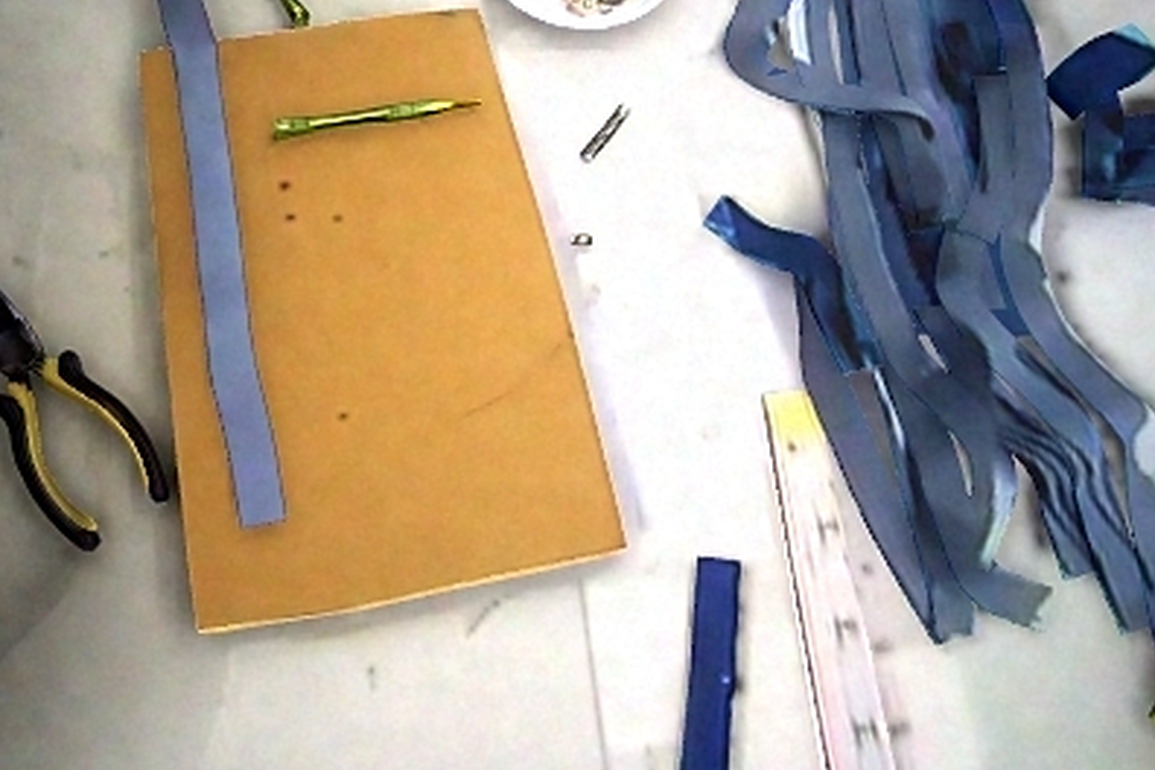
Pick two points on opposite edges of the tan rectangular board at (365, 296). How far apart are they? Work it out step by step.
Actual size ≈ 28.2 cm
Opposite edges: (322, 23), (413, 597)
Apparent size = sqrt((413 - 322)^2 + (597 - 23)^2) = 581 px
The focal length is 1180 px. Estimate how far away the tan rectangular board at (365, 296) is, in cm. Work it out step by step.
Distance = focal length * actual size / apparent size = 1180 * 28.2 / 581 = 57.3 cm
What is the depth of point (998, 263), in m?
0.580
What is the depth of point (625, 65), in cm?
61.3
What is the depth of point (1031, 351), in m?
0.572
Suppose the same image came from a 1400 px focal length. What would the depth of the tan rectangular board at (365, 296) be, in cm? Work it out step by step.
Distance = focal length * actual size / apparent size = 1400 * 28.2 / 581 = 68.0 cm
